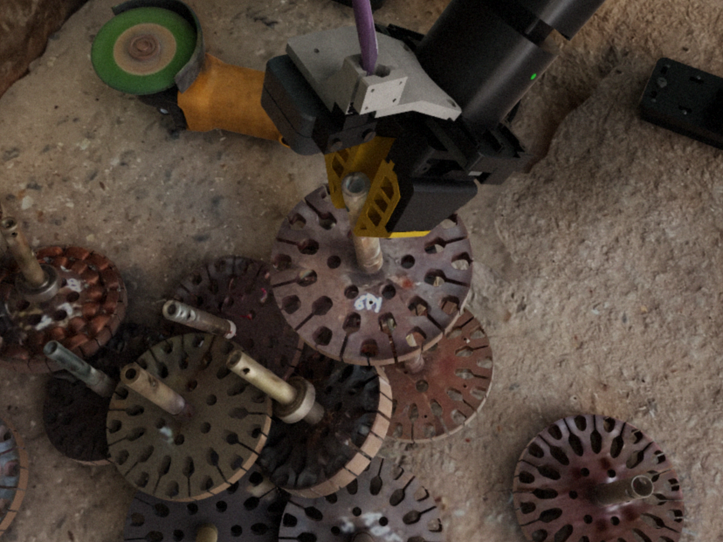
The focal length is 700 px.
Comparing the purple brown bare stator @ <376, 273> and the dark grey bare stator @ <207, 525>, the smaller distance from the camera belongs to the purple brown bare stator.
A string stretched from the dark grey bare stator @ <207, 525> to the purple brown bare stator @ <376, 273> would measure 0.27 metres.
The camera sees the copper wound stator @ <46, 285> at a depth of 0.62 metres.
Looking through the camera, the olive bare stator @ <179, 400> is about 0.55 metres away.
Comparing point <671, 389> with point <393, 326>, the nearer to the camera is point <393, 326>.
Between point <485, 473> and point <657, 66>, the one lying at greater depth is point <657, 66>.
